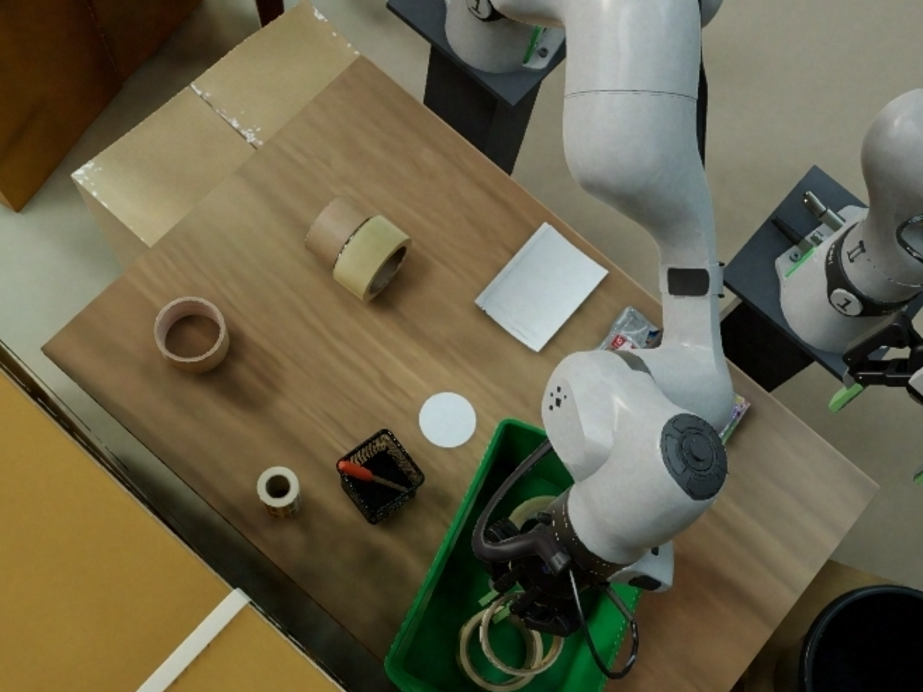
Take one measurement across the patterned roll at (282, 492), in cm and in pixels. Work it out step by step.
True span ≈ 4.9 cm
Edges: (257, 492), (300, 492)
Span in pixels = 300 - 257 = 43 px
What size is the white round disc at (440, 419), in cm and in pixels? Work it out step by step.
True span ≈ 7.2 cm
Edges: (419, 419), (475, 419)
Span in pixels = 475 - 419 = 56 px
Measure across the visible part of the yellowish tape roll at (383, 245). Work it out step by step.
True span ≈ 9.9 cm
Edges: (348, 289), (395, 226)
Span in pixels = √((395 - 348)² + (289 - 226)²) = 79 px
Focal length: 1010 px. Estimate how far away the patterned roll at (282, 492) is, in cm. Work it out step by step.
Distance = focal length · true span / span in pixels = 1010 · 4.9 / 43 = 115.1 cm
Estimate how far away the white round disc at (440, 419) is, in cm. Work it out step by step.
Distance = focal length · true span / span in pixels = 1010 · 7.2 / 56 = 129.9 cm
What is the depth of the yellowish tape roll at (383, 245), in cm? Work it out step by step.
Distance = focal length · true span / span in pixels = 1010 · 9.9 / 79 = 126.6 cm
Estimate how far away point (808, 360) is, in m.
1.475
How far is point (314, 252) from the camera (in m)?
1.292
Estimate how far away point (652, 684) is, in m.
1.231
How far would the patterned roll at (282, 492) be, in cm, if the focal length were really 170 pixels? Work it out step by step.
Distance = focal length · true span / span in pixels = 170 · 4.9 / 43 = 19.4 cm
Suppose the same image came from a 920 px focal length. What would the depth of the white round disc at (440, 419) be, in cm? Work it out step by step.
Distance = focal length · true span / span in pixels = 920 · 7.2 / 56 = 118.3 cm
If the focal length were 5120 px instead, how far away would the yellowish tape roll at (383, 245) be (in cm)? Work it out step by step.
Distance = focal length · true span / span in pixels = 5120 · 9.9 / 79 = 641.6 cm
